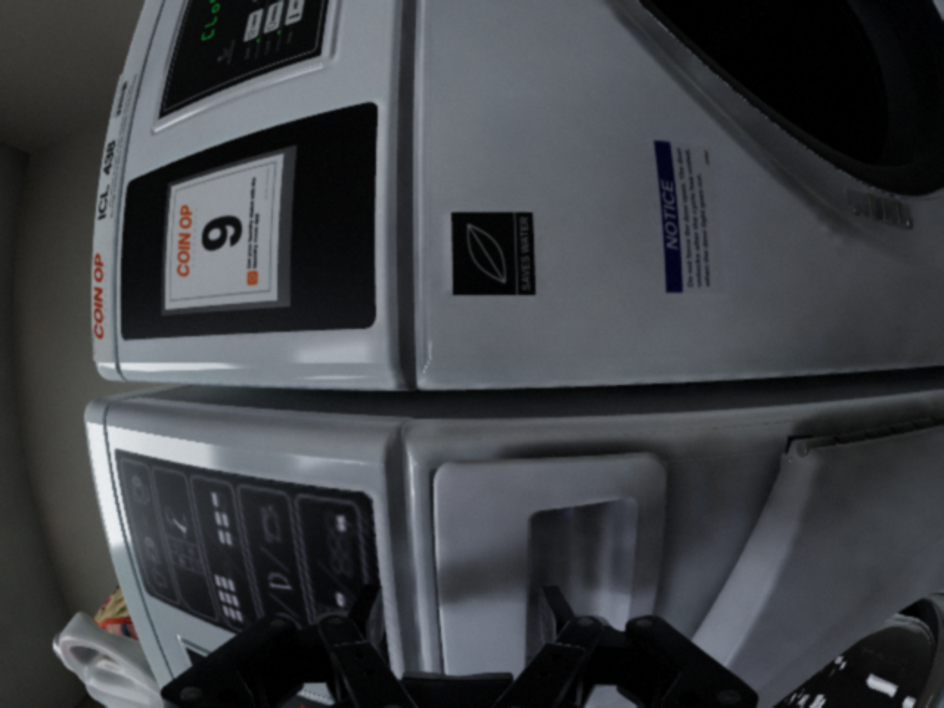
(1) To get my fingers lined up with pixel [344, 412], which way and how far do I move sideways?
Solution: left: 6.3 cm
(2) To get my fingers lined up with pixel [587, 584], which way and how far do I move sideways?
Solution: right: 5.8 cm
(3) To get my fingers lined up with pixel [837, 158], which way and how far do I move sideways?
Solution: right: 24.7 cm
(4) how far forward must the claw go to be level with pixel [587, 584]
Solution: roughly 1.4 cm
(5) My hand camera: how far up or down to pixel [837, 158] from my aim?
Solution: up: 23.8 cm
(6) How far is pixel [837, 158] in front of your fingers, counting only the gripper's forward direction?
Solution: roughly 0.7 cm
